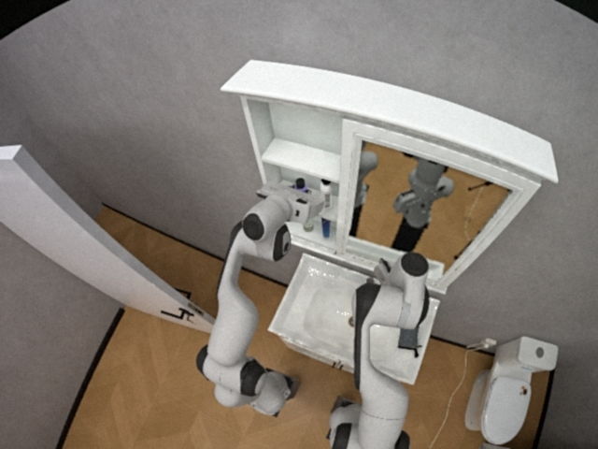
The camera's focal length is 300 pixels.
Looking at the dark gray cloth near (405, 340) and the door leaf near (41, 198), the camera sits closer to the door leaf.
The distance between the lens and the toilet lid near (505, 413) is 1341 mm.
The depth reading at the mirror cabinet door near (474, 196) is 647 mm.
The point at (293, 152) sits 900 mm from the camera.
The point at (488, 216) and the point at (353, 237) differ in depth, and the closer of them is the point at (488, 216).
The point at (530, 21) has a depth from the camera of 345 mm.
